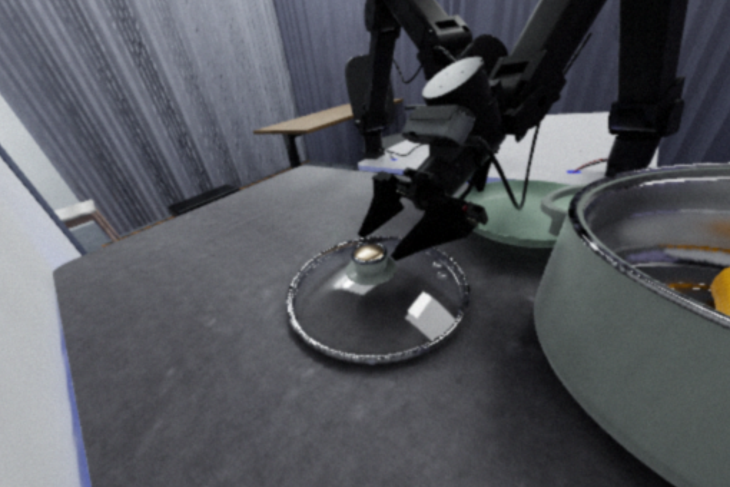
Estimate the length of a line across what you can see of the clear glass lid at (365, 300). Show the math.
Actual size ≈ 22.4 cm
Edges: (286, 300), (469, 300)
Size in pixels = 469 − 286 = 183 px
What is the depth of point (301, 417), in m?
0.24
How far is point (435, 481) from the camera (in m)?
0.19
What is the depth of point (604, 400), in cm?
17.2
